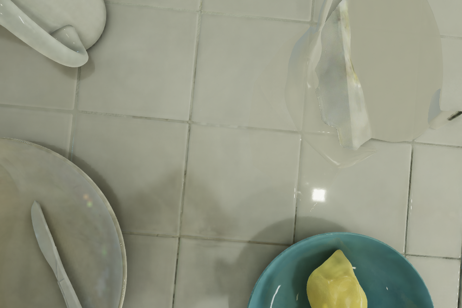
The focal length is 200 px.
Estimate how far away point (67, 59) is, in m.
0.157
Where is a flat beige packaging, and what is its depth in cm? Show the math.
Pixel: (404, 63)
Edges: (318, 85), (441, 47)
Apparent size = sqrt((441 - 318)**2 + (85 - 47)**2) = 129 px
Actual size ~ 13.2 cm
Depth = focal length * actual size / apparent size = 200 * 13.2 / 129 = 20.5 cm
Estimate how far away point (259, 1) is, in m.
0.204
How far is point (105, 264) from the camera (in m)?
0.180
